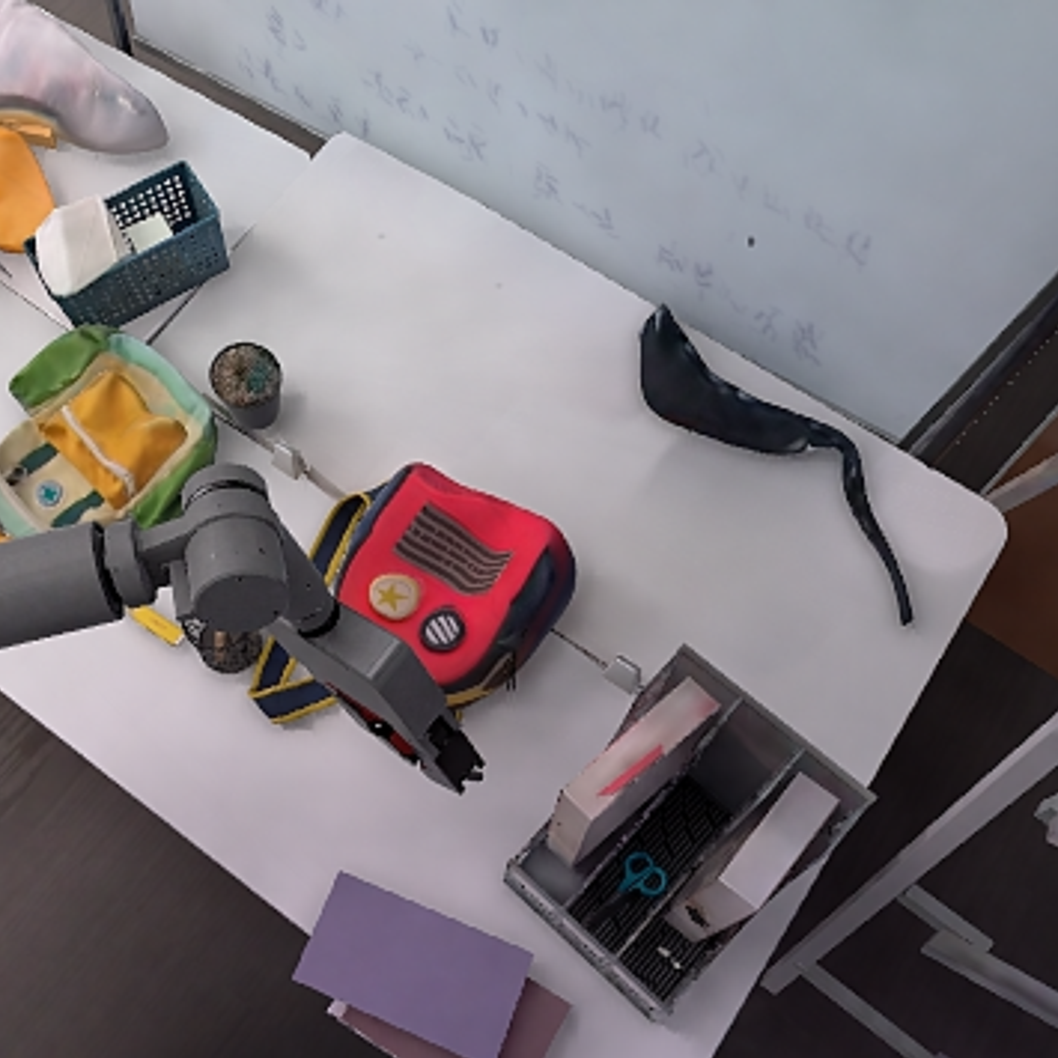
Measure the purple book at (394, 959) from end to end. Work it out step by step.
Real size ≈ 23.9 cm
Opposite edges: (316, 926), (512, 1010)
Size in the image = sqrt((512 - 316)^2 + (1010 - 926)^2) = 213 px
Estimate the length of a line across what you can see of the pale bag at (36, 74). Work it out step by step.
Real size ≈ 18.3 cm
Opposite edges: (16, 130), (56, 24)
Size in the image = sqrt((56 - 16)^2 + (130 - 24)^2) = 113 px
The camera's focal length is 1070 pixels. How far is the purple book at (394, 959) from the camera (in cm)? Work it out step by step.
Distance = focal length * real size / size in the image = 1070 * 23.9 / 213 = 120.1 cm
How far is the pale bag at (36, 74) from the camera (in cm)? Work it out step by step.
Distance = focal length * real size / size in the image = 1070 * 18.3 / 113 = 173.3 cm
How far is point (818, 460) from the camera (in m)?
1.520
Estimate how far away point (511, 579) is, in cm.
132.0
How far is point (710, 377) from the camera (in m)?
1.551
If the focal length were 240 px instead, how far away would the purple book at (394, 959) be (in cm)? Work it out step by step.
Distance = focal length * real size / size in the image = 240 * 23.9 / 213 = 26.9 cm
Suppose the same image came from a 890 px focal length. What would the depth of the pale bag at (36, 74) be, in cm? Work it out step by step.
Distance = focal length * real size / size in the image = 890 * 18.3 / 113 = 144.1 cm
